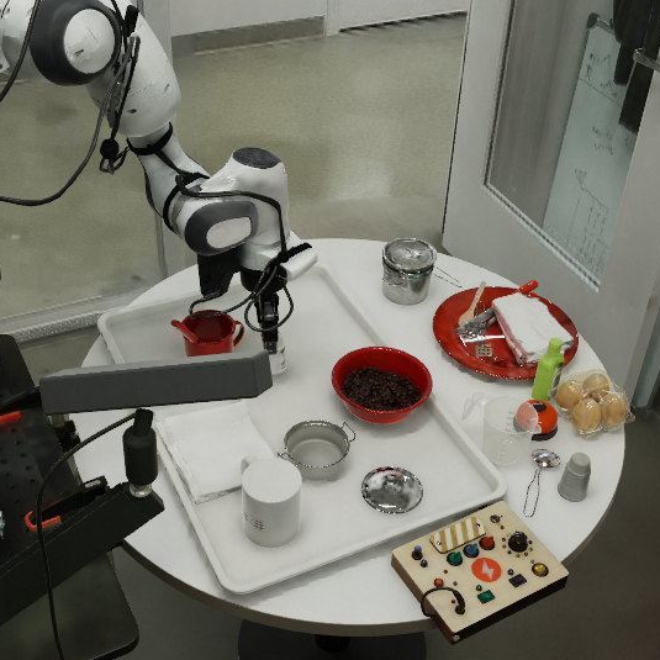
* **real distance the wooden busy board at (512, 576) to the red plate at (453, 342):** 0.51 m
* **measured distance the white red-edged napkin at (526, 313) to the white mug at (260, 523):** 0.67 m
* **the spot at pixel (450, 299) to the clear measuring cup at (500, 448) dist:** 0.40 m
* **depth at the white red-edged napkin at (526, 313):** 1.78 m
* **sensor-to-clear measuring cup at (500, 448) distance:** 1.51 m
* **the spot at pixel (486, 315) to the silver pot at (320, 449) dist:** 0.45 m
